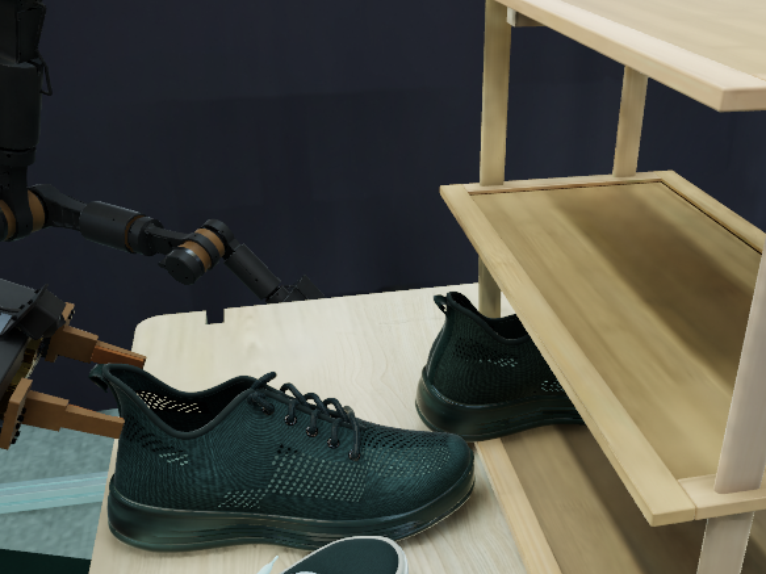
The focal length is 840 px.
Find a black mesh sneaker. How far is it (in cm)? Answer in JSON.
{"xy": [260, 477], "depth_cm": 58.2}
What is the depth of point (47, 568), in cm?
135.2
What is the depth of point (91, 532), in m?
1.78
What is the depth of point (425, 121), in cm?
202.2
